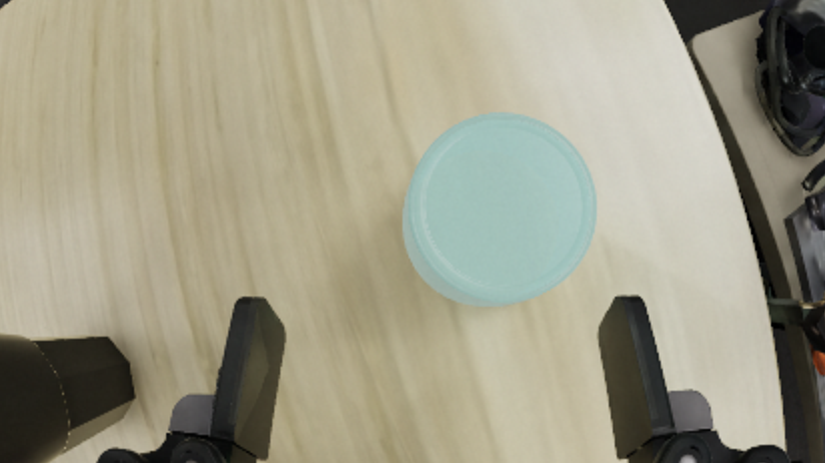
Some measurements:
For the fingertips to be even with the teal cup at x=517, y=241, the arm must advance 0.01 metres.
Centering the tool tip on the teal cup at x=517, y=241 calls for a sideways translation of 0.02 metres right.
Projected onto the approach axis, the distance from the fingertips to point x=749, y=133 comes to 0.18 metres.
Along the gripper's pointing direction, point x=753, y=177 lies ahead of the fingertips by 0.15 metres.
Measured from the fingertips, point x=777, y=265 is 0.34 metres away.
